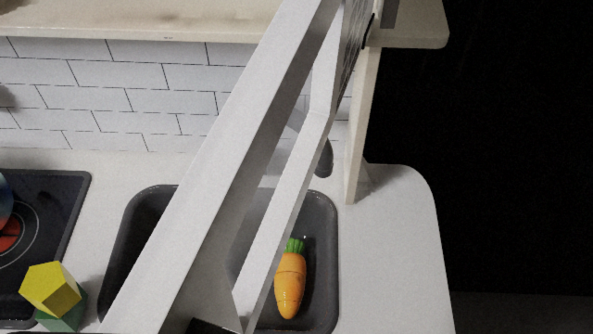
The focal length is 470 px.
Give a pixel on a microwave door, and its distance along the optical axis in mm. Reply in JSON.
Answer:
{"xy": [211, 289], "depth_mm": 120}

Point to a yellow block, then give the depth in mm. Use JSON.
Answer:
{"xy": [52, 279], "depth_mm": 416}

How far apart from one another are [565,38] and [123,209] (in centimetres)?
126.4

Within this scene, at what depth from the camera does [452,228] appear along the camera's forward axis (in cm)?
116.0

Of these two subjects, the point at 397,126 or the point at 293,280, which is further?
the point at 397,126

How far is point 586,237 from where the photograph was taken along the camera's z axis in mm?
1145

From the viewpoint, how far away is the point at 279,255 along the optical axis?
0.220 metres

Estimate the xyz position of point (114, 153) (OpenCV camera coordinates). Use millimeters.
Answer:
(-230, -17, 599)

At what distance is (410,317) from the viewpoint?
1.555 ft

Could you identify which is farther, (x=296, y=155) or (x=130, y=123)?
(x=130, y=123)

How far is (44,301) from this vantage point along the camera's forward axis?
40.6 cm

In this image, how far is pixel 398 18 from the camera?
337 mm

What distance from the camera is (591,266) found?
3.609ft

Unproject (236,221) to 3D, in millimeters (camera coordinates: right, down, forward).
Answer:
(-16, 14, 124)

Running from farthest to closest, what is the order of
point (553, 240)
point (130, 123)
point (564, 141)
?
point (564, 141), point (553, 240), point (130, 123)

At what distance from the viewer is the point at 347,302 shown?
48.3 centimetres

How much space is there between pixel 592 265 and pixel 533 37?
0.647m

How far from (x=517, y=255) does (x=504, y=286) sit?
0.299 feet

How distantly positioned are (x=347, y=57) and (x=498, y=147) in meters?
1.185
